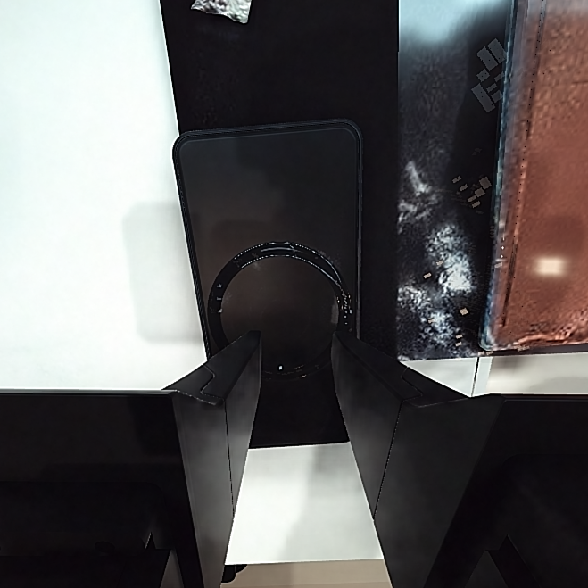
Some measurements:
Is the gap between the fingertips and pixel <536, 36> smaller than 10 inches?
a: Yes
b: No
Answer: a: Yes
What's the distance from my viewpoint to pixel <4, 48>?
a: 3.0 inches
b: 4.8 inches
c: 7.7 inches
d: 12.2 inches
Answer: b: 4.8 inches
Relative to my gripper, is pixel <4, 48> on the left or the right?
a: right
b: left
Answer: b: left
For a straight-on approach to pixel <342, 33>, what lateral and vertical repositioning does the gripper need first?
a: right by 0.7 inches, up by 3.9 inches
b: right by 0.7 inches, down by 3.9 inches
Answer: a: right by 0.7 inches, up by 3.9 inches
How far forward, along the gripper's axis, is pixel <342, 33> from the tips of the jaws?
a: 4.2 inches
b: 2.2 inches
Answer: b: 2.2 inches
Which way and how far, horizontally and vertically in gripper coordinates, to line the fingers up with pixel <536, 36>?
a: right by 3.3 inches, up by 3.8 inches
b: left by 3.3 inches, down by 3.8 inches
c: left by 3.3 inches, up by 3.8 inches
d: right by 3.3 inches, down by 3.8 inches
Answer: a: right by 3.3 inches, up by 3.8 inches
